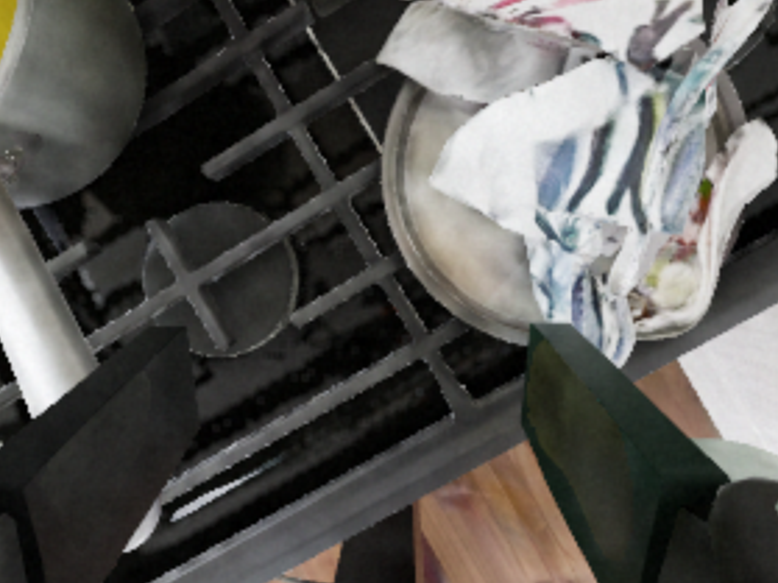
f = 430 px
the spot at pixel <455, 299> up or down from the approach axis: down
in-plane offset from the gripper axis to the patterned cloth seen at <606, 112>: 8 cm to the right, 5 cm up
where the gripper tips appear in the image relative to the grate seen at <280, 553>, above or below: above
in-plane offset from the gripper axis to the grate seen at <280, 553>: 6 cm to the left, 19 cm down
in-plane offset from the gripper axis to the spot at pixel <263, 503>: 8 cm to the left, 19 cm down
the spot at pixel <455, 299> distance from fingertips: 16 cm
